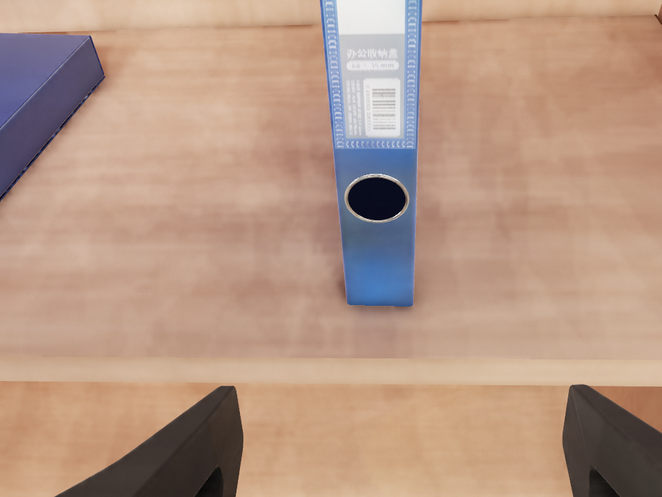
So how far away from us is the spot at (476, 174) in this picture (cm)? Approx. 40.7 cm
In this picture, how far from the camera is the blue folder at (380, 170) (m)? Approx. 0.267 m
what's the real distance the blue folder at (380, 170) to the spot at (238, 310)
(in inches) Approx. 4.8 in
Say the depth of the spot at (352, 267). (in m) Approx. 0.313 m
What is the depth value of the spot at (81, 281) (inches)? Approx. 14.3 in
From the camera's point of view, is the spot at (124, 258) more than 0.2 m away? Yes
